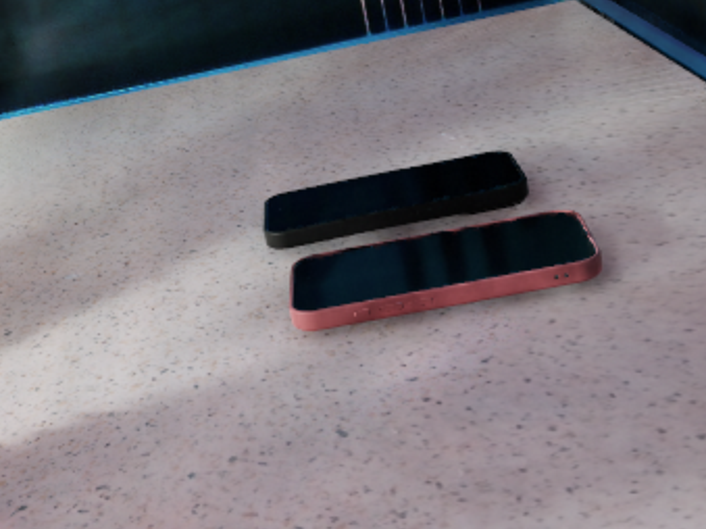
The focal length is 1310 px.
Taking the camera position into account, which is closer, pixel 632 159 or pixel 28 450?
pixel 28 450

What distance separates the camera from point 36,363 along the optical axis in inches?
25.28

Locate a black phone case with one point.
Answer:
[307,238]

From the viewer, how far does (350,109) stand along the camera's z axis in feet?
3.195

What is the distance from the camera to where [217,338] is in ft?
2.063

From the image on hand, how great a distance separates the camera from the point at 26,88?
4.042ft

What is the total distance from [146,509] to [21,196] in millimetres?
478

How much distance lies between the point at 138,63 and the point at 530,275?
71.8 cm

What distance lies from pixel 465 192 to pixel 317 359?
0.583 ft

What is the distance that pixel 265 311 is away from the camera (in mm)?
648

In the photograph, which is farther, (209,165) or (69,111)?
(69,111)

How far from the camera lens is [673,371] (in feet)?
1.692

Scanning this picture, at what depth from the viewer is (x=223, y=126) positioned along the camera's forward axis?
1.000m

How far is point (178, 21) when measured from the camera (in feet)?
4.009

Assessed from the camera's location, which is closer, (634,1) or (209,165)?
(209,165)

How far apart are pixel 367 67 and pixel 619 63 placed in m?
0.229

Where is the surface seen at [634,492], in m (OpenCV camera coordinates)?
(0.095, 0.077, 0.445)

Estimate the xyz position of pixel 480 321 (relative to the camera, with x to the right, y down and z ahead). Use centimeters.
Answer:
(5.7, 2.6, 59.1)

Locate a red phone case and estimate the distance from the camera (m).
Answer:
(417, 305), 0.608 m
